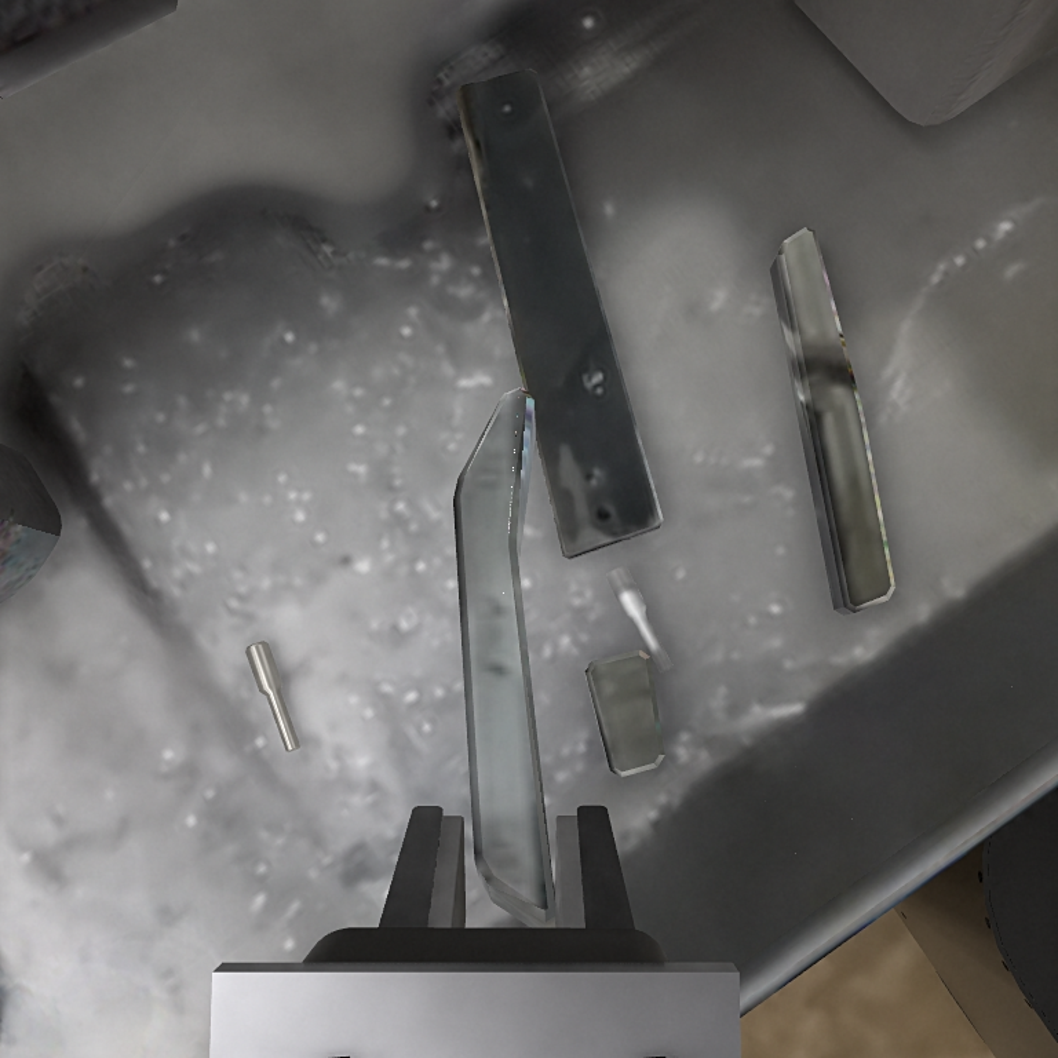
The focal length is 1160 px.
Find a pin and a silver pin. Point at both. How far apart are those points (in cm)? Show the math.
Pin: pixel (620, 582), depth ≈ 29.5 cm
Silver pin: pixel (270, 686), depth ≈ 29.4 cm
Offset across the image ≈ 9.3 cm
Depth offset = 29.5 - 29.4 = 0.1 cm
Total distance = sqrt(offset across the image^2 + depth offset^2) = sqrt(9.3^2 + 0.1^2) = 9.3 cm
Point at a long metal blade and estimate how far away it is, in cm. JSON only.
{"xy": [520, 841], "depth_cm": 17.0}
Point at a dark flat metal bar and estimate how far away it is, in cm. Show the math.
Position in the image: (509, 128)
Edge pixels: (497, 75), (614, 543)
Span in the image = sqrt((614 - 497)^2 + (543 - 75)^2) = 482 px
True span ≈ 13.0 cm
Distance from the camera = focal length * true span / span in the image = 1160 * 13.0 / 482 = 31.3 cm
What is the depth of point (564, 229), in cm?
30.6
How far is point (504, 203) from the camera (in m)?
0.307
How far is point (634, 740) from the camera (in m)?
0.285
